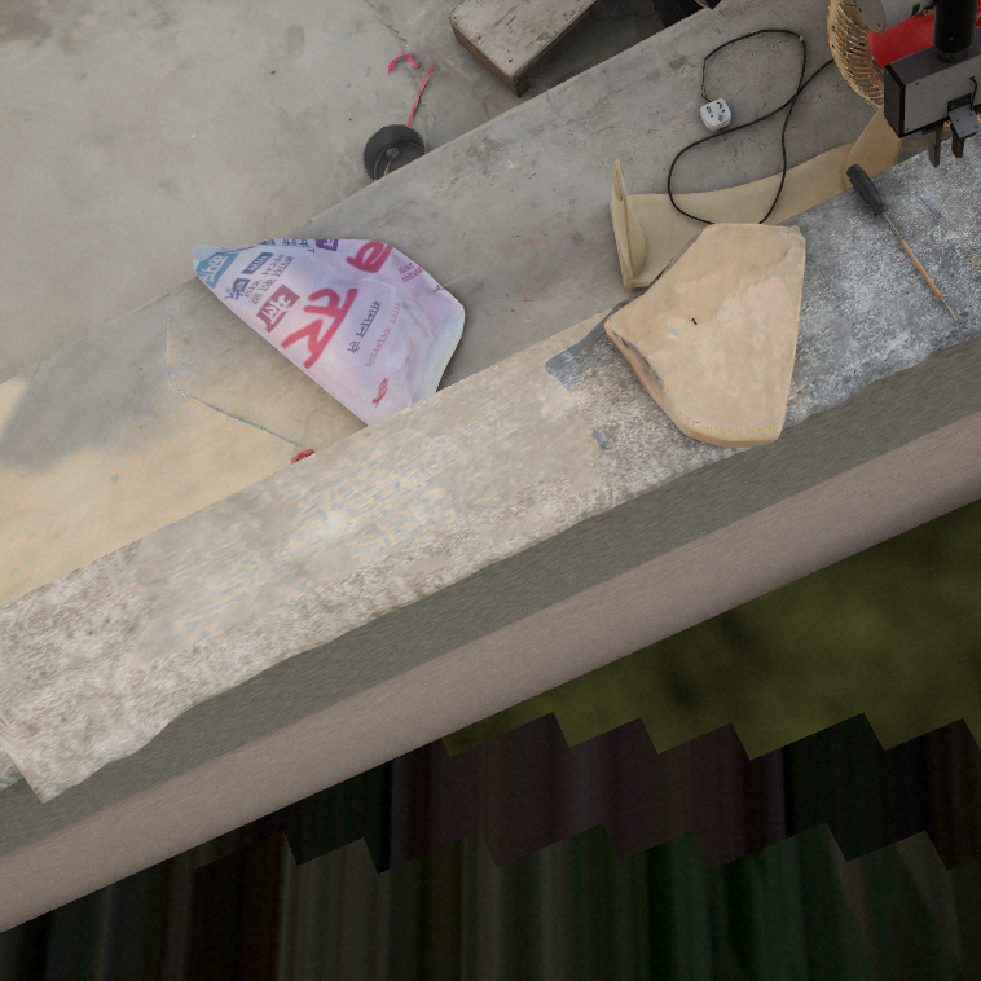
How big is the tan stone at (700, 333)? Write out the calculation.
Real size: about 28.6 cm
Endpoints: (690, 437), (711, 225)
Apparent size = sqrt((711 - 690)^2 + (437 - 225)^2) = 213 px
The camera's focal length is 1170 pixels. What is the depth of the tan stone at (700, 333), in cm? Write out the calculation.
Distance = focal length * real size / apparent size = 1170 * 28.6 / 213 = 157.1 cm
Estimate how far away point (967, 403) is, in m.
2.117
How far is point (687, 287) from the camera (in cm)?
154.8
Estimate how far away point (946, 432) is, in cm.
246.2
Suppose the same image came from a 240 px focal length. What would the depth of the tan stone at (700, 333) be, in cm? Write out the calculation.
Distance = focal length * real size / apparent size = 240 * 28.6 / 213 = 32.2 cm
